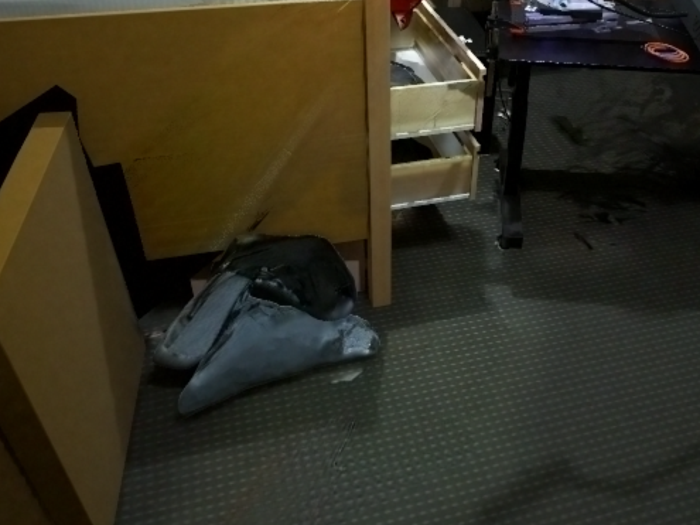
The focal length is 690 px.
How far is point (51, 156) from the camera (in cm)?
144.3
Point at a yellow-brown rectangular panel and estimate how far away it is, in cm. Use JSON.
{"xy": [36, 343], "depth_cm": 127.9}
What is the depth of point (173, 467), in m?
1.758
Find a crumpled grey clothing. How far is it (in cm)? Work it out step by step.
Location: (239, 347)
Edges: (241, 276), (276, 380)
Apparent size = √((276 - 241)² + (380 - 276)²) = 110 px
Actual size ≈ 30.6 cm
Distance from the camera = focal length · actual size / apparent size = 690 · 30.6 / 110 = 191.9 cm
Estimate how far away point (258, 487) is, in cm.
172.4
